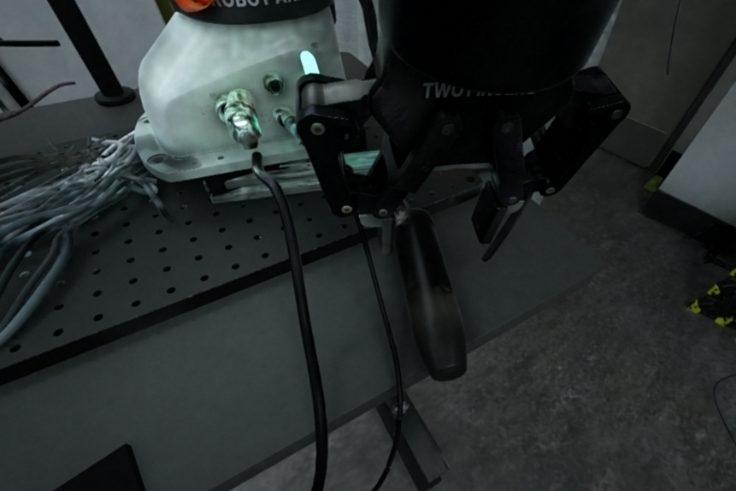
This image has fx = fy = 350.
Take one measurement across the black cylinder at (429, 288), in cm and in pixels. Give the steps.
Real size ≈ 3.8 cm
Edge pixels: (404, 295), (451, 284)
Size in the image = √((451 − 404)² + (295 − 284)²) = 48 px
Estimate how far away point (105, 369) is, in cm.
25.5
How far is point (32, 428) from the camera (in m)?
0.229
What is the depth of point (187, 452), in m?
0.222
